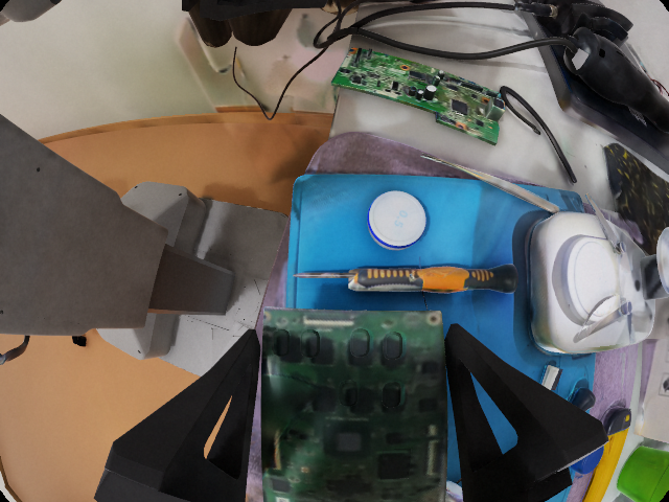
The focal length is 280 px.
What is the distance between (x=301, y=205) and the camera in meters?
0.175

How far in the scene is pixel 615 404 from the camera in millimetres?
130

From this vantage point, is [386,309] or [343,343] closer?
[343,343]

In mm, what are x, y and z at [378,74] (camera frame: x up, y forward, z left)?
(146, 201, -37)

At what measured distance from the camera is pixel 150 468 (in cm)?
4.0

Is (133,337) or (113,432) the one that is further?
(113,432)

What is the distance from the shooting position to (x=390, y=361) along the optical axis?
11.0 centimetres

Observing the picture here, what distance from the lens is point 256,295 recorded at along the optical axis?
711 mm

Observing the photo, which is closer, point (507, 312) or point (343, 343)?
point (343, 343)

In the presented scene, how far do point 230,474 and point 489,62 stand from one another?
0.361 m

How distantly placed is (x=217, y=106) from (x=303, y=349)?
122.0cm

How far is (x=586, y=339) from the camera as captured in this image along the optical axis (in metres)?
0.123

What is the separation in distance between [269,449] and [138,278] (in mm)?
343

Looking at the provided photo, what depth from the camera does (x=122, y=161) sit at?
1.127 m

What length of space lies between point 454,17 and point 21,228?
19.63 inches

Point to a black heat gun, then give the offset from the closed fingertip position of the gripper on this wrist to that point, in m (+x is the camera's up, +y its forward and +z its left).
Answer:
[604,80], offset (0.200, 0.029, -0.249)

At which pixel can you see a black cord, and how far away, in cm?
(398, 9), 20.0 cm

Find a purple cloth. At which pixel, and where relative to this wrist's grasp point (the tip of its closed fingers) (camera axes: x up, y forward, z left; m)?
(405, 157), offset (0.101, 0.066, -0.040)

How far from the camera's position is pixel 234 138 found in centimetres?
110.4

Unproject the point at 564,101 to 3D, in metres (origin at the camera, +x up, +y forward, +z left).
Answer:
(0.147, 0.186, -0.227)

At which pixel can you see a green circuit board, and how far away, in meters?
(455, 112), 0.190 meters
